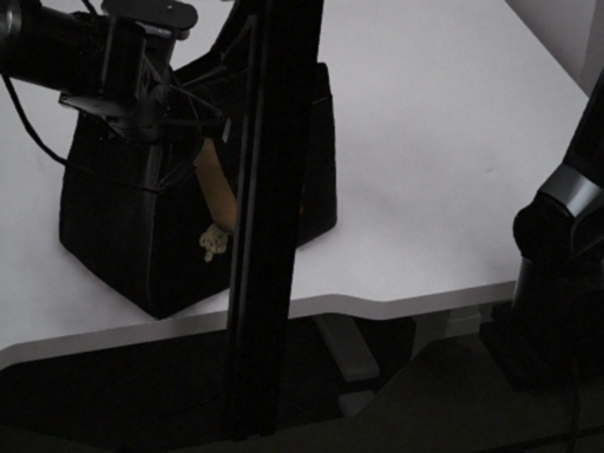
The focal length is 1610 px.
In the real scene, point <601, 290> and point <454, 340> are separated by 17 centimeters, point to point.
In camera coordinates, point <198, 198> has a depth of 151 centimeters.
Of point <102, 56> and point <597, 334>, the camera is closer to point <102, 56>.
